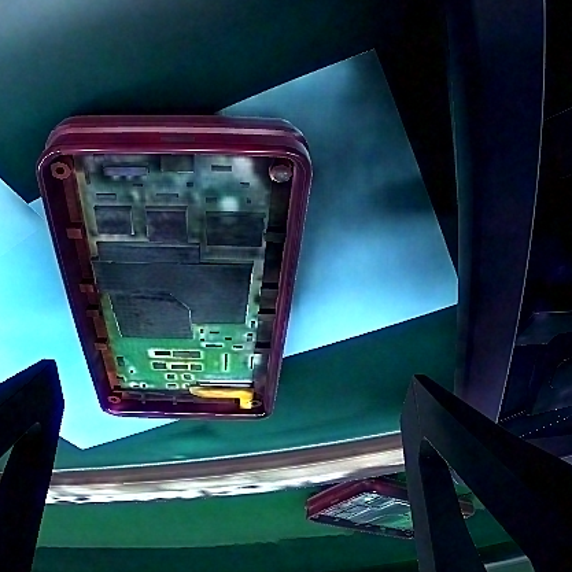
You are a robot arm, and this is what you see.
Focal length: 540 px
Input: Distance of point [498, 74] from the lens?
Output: 6.8 cm, roughly.
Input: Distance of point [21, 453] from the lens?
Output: 9.8 cm, roughly.
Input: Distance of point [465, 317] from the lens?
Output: 11.1 cm, roughly.
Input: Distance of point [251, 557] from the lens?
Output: 42.6 cm, roughly.
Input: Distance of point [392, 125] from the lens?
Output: 11.6 cm, roughly.
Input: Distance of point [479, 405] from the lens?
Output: 13.4 cm, roughly.
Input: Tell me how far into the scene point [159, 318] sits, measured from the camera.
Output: Somewhere near 14.1 cm.
